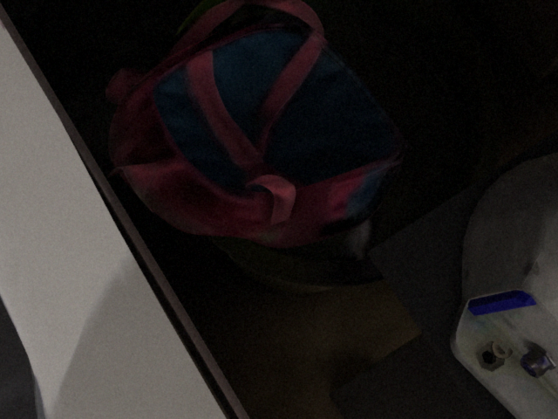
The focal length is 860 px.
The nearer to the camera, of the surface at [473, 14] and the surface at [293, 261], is the surface at [293, 261].
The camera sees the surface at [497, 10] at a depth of 153 cm.
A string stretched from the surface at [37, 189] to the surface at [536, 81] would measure 125 cm.
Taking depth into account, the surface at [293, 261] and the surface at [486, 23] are 80 cm apart.
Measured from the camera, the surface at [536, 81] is 154 cm away.
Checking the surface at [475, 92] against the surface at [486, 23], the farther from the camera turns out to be the surface at [486, 23].
